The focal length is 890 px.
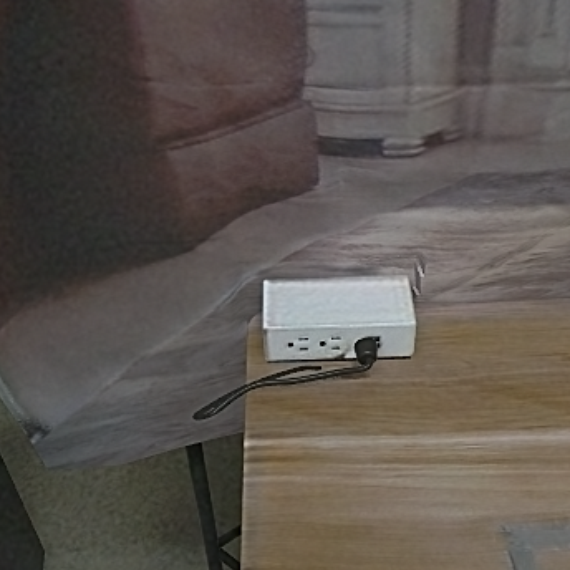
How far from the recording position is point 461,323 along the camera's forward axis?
863mm

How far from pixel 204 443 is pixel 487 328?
110.0 cm

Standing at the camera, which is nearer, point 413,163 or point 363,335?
point 413,163

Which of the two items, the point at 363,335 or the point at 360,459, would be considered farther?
the point at 363,335

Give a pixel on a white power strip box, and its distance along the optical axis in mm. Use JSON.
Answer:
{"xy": [373, 325], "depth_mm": 801}

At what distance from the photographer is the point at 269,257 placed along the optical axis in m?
0.858

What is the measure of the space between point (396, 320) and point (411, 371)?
5.4 centimetres

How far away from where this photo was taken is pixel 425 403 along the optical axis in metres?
0.790

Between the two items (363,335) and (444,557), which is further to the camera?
(363,335)

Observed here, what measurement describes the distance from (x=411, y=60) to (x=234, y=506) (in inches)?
48.85

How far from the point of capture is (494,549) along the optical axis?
2.222 feet

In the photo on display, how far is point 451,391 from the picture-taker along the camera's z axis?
31.47 inches

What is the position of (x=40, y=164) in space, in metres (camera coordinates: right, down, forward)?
(-0.206, -0.100, 0.765)

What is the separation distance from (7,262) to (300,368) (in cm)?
28.2

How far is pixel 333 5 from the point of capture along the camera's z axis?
63.8 centimetres

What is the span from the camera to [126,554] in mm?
1660

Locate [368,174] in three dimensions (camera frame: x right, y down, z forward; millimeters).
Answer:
(71, -92, 758)

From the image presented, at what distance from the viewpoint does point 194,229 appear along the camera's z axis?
82.7cm
